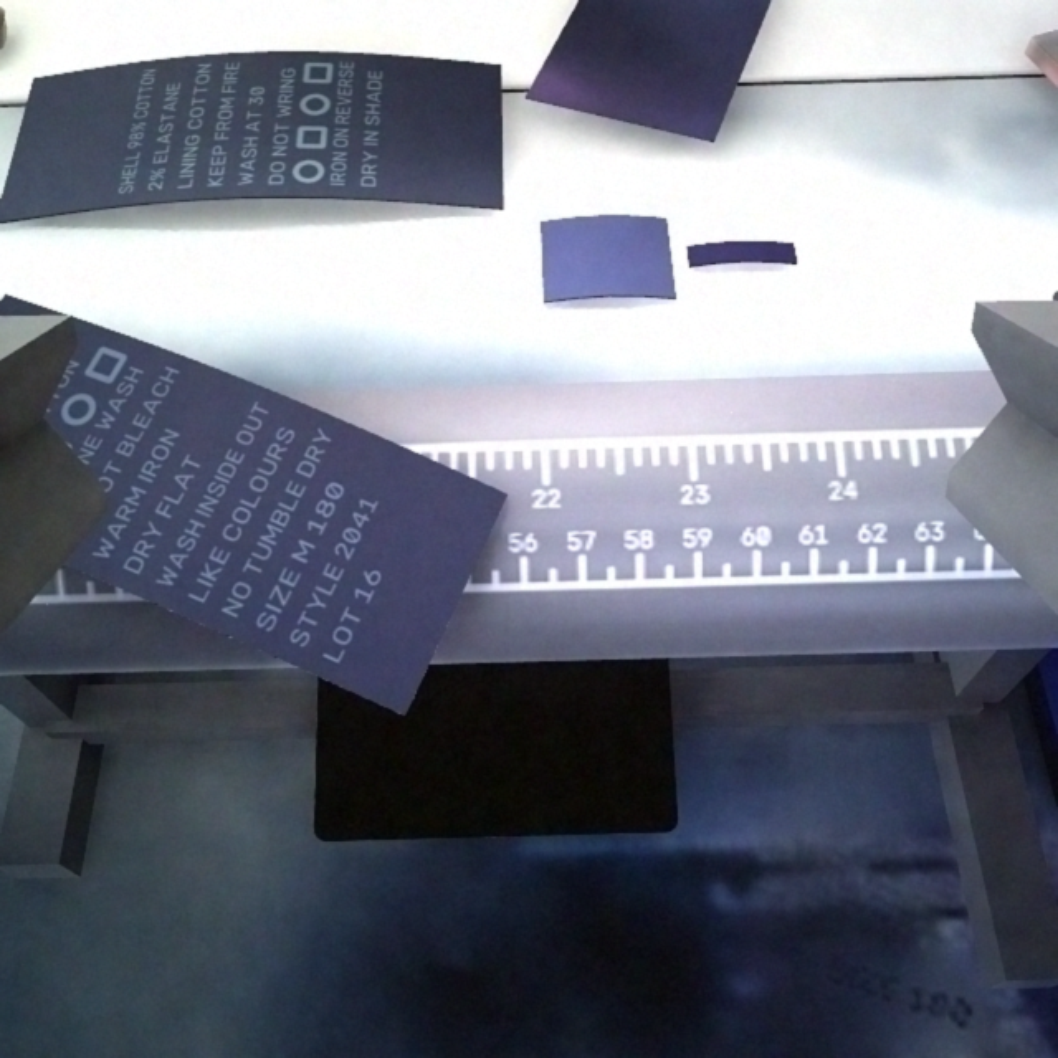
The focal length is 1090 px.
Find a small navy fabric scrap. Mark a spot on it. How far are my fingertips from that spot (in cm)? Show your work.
Where the fingertips would meet: pixel (525, 363), depth ≈ 11.8 cm
Small navy fabric scrap: pixel (620, 243), depth ≈ 20.3 cm
Forward = object depth - fingertip depth = 20.3 - 11.8 = 8.5 cm
Right of the fingertips ≈ 1.7 cm
Down from the fingertips ≈ -3.5 cm
Total distance = sqrt(forward^2 + right^2 + down^2) = sqrt(8.5^2 + 1.7^2 + (-3.5)^2) = 9.3 cm
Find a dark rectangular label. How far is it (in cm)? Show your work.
Position in the image: (202, 463)
Edge pixels: (195, 621), (293, 400)
Span in pixels = sqrt((293 - 195)^2 + (621 - 400)^2) = 242 px
Physical span ≈ 4.0 cm
Depth = focal length * physical span / span in pixels = 1090 * 4.0 / 242 = 18.0 cm
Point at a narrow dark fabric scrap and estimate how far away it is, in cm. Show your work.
Position in the image: (736, 250)
Edge pixels: (687, 254), (794, 251)
Span in pixels = sqrt((794 - 687)^2 + (254 - 251)^2) = 107 px
Physical span ≈ 2.0 cm
Depth = focal length * physical span / span in pixels = 1090 * 2.0 / 107 = 20.4 cm
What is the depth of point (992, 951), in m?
0.807
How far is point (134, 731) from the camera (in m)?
0.876
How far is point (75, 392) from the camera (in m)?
0.185
